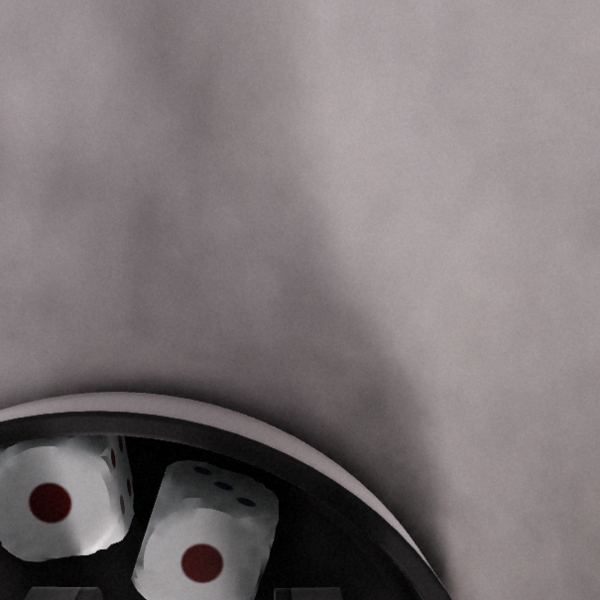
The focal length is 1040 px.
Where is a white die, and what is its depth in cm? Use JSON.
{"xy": [93, 484], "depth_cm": 10.2}
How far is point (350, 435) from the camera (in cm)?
11.6
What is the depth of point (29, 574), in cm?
11.7
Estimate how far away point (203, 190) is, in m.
0.109
